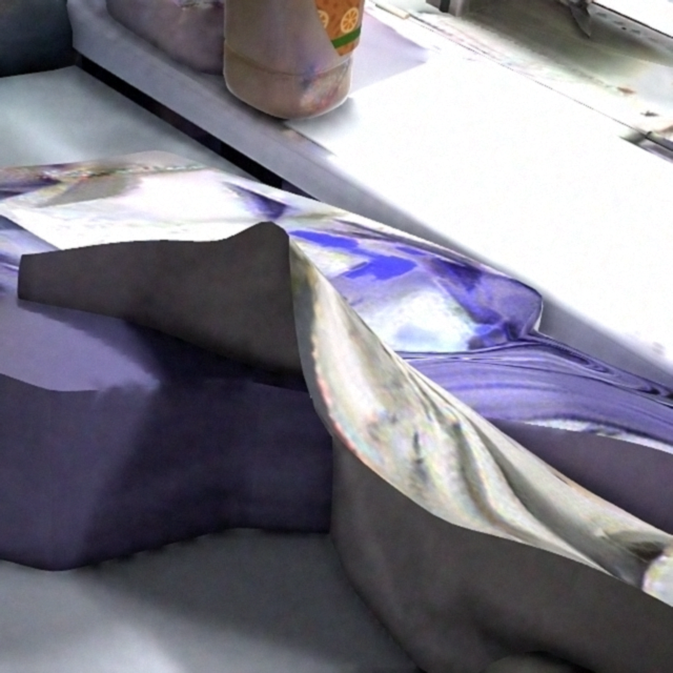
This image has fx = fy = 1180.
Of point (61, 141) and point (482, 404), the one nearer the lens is point (482, 404).
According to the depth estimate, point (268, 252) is 502 mm from the camera.
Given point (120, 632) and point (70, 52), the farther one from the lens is point (70, 52).
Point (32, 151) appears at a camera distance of 888 mm.
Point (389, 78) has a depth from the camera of 935 mm.
